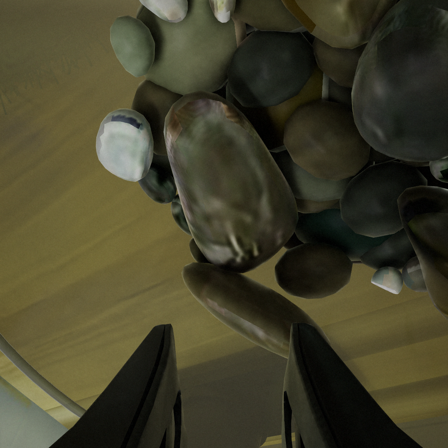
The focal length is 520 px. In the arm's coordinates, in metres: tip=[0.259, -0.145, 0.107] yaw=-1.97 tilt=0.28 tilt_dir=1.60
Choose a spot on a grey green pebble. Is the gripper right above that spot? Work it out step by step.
Grey green pebble: pixel (128, 42)
Spot straight below the gripper: (296, 134)
Error right in the picture ≈ -0.050 m
Error up in the picture ≈ 0.029 m
Picture right, in the arm's axes = (cos(yaw), sin(yaw)) = (cos(-1.97), sin(-1.97)) = (-0.389, -0.921)
Picture up, in the arm's axes = (-sin(yaw), cos(yaw)) = (0.921, -0.389)
Move = error right × picture right + error up × picture up = -0.050 × (-0.389, -0.921) + 0.029 × (0.921, -0.389) = (0.046, 0.035) m
New position = tip + move = (0.259, -0.145) + (0.046, 0.035) = (0.305, -0.110) m
Length of the move = √(0.046² + 0.035²) = 0.058 m
Lined up (within 0.02 m)? 0.058 ≥ 0.02, so no
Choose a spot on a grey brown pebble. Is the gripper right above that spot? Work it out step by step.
Grey brown pebble: pixel (221, 157)
Spot straight below the gripper: (296, 134)
Error right in the picture ≈ -0.019 m
Error up in the picture ≈ 0.001 m
Picture right, in the arm's axes = (cos(yaw), sin(yaw)) = (cos(-1.97), sin(-1.97)) = (-0.389, -0.921)
Picture up, in the arm's axes = (-sin(yaw), cos(yaw)) = (0.921, -0.389)
Move = error right × picture right + error up × picture up = -0.019 × (-0.389, -0.921) + 0.001 × (0.921, -0.389) = (0.008, 0.017) m
New position = tip + move = (0.259, -0.145) + (0.008, 0.017) = (0.267, -0.128) m
Length of the move = √(0.008² + 0.017²) = 0.019 m
Lined up (within 0.02 m)? 0.019 < 0.02, so yes
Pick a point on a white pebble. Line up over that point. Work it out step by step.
White pebble: pixel (124, 130)
Spot straight below the gripper: (296, 134)
Error right in the picture ≈ -0.055 m
Error up in the picture ≈ 0.001 m
Picture right, in the arm's axes = (cos(yaw), sin(yaw)) = (cos(-1.97), sin(-1.97)) = (-0.389, -0.921)
Picture up, in the arm's axes = (-sin(yaw), cos(yaw)) = (0.921, -0.389)
Move = error right × picture right + error up × picture up = -0.055 × (-0.389, -0.921) + 0.001 × (0.921, -0.389) = (0.022, 0.050) m
New position = tip + move = (0.259, -0.145) + (0.022, 0.050) = (0.281, -0.095) m
Length of the move = √(0.022² + 0.050²) = 0.055 m
Lined up already (within 0.02 m)? 0.055 ≥ 0.02, so no
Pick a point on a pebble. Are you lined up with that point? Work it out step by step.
Pebble: pixel (392, 278)
Spot straight below the gripper: (296, 134)
Error right in the picture ≈ 0.040 m
Error up in the picture ≈ -0.058 m
Picture right, in the arm's axes = (cos(yaw), sin(yaw)) = (cos(-1.97), sin(-1.97)) = (-0.389, -0.921)
Picture up, in the arm's axes = (-sin(yaw), cos(yaw)) = (0.921, -0.389)
Move = error right × picture right + error up × picture up = 0.040 × (-0.389, -0.921) + (-0.058) × (0.921, -0.389) = (-0.069, -0.014) m
New position = tip + move = (0.259, -0.145) + (-0.069, -0.014) = (0.190, -0.159) m
Length of the move = √((-0.069)² + (-0.014)²) = 0.070 m
Lined up (within 0.02 m)? 0.070 ≥ 0.02, so no
